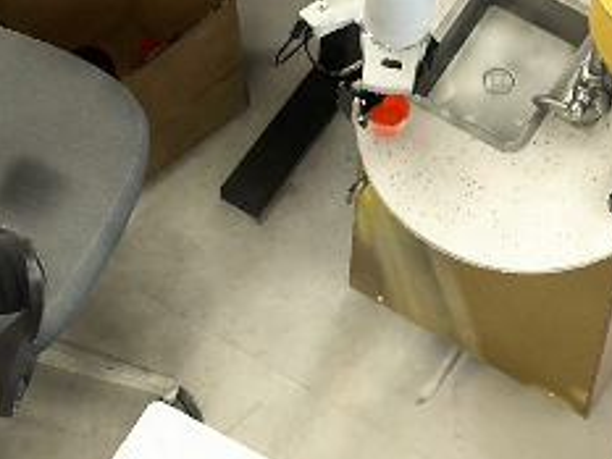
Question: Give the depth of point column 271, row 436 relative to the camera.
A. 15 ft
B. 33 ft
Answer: A.

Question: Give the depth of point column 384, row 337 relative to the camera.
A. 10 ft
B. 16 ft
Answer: B.

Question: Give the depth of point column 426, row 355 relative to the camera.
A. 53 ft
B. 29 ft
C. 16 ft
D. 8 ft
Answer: C.

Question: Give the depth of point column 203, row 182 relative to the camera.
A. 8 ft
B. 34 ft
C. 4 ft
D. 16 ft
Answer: D.

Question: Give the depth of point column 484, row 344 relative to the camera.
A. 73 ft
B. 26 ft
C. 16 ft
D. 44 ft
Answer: C.

